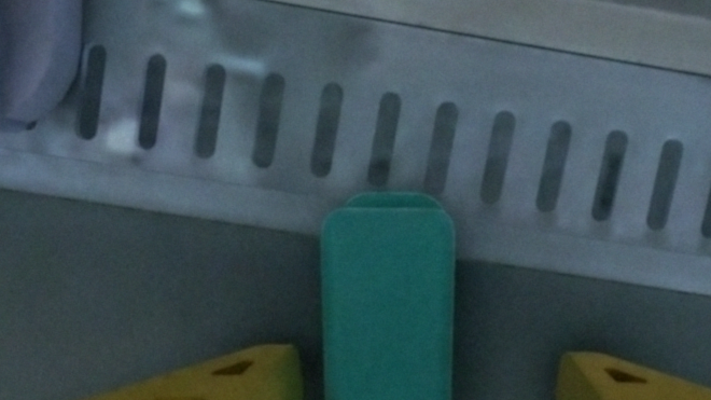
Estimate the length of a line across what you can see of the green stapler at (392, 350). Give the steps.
Physical span ≈ 1.9 cm
Endpoints: (324, 350), (452, 350)
Span in the image = 452 − 324 = 128 px
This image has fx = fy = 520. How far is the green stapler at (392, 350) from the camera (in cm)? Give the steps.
Depth = focal length × physical span ÷ span in the image = 520 × 1.9 ÷ 128 = 7.7 cm
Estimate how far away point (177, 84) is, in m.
0.097
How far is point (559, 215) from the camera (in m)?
0.101
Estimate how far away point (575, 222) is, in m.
0.101
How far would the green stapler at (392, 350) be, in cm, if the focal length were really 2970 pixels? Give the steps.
Depth = focal length × physical span ÷ span in the image = 2970 × 1.9 ÷ 128 = 44.1 cm
